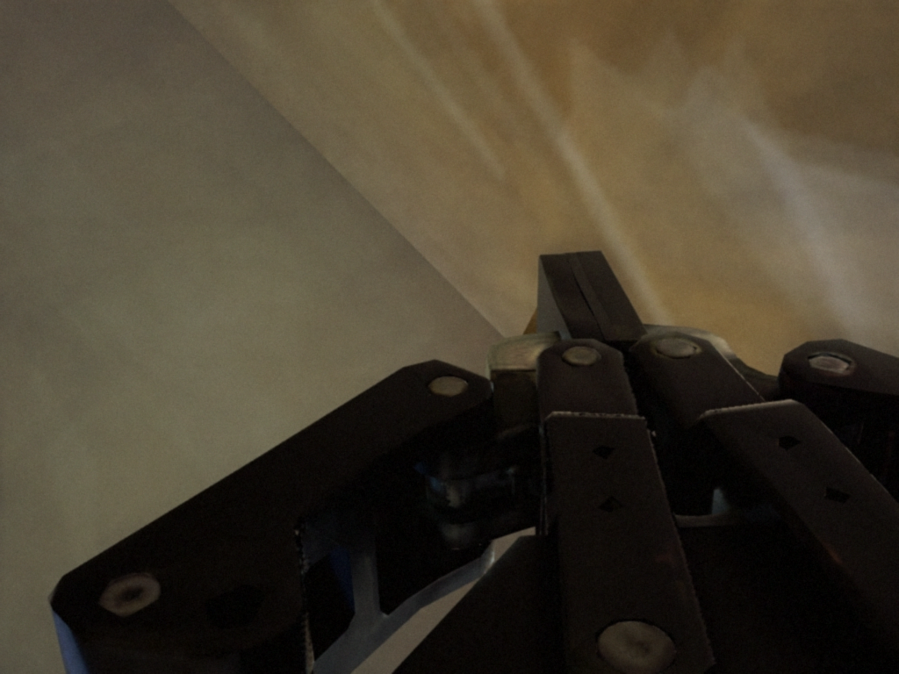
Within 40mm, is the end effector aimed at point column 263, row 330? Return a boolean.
False
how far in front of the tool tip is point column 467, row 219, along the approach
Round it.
Approx. 6cm.
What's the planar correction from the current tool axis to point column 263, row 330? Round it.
Left by 6cm, then down by 3cm.
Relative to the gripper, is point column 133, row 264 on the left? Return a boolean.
True
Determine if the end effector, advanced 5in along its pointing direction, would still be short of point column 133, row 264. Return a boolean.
False
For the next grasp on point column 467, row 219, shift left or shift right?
Left.
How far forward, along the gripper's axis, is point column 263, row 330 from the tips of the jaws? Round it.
Approx. 6cm.
